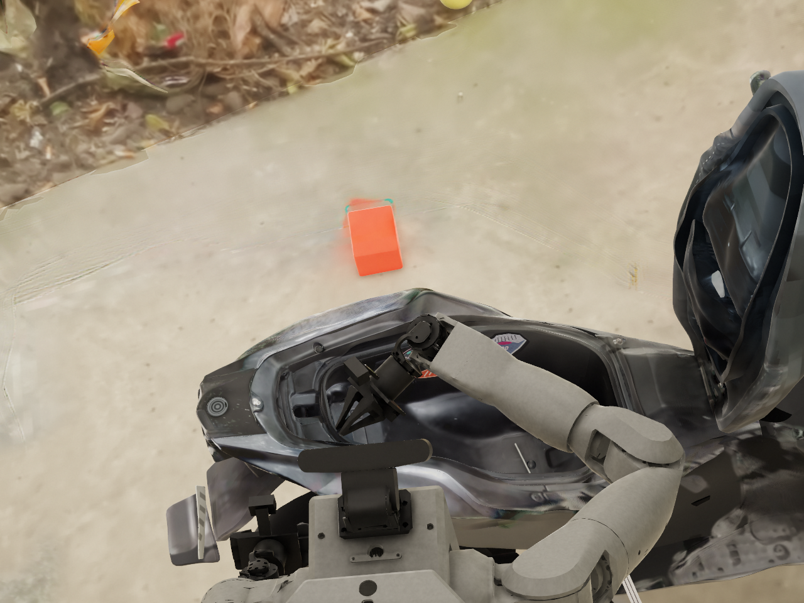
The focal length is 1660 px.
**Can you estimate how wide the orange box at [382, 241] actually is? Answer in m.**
0.12

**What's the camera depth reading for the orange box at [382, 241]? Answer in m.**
4.15

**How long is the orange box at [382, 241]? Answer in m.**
0.16

